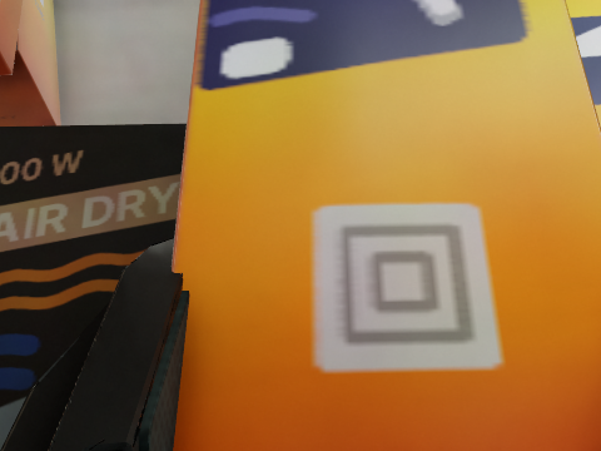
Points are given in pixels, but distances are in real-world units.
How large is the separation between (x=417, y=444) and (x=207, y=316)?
0.087ft

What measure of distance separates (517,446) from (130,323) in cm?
4.2

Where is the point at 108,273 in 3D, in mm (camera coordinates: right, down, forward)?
(-60, 15, 202)

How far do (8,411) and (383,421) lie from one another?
0.151 m

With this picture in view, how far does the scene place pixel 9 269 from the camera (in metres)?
0.202

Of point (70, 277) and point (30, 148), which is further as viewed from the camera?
point (30, 148)

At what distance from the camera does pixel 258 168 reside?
0.080 metres

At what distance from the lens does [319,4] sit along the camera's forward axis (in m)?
0.093

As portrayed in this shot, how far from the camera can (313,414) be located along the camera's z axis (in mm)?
66

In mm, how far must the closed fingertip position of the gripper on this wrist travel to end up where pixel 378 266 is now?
33

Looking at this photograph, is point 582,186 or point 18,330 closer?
point 582,186

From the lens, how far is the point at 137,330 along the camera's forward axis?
0.066 m

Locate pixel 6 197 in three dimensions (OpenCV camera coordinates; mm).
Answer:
(-97, -9, 213)

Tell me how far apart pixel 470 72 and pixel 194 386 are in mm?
55

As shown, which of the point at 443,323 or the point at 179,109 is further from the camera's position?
the point at 179,109

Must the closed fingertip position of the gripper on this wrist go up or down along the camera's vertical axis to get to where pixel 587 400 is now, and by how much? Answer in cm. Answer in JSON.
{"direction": "down", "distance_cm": 1.7}

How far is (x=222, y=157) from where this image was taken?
0.267ft

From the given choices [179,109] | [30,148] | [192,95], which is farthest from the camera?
[179,109]

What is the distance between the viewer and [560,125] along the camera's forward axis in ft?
0.268

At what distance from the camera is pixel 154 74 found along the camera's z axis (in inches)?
12.16

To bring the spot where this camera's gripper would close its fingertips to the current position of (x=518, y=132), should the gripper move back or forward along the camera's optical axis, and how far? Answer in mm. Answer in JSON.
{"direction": "back", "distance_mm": 24}

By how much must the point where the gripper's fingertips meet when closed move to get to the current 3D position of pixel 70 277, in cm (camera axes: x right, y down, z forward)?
(-8.5, 1.5, 9.6)

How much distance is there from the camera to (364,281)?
0.072 m

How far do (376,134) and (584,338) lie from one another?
35mm

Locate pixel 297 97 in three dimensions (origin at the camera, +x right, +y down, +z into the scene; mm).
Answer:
(0, -17, 85)

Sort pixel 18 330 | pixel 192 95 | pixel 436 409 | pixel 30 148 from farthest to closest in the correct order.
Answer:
pixel 30 148, pixel 18 330, pixel 192 95, pixel 436 409
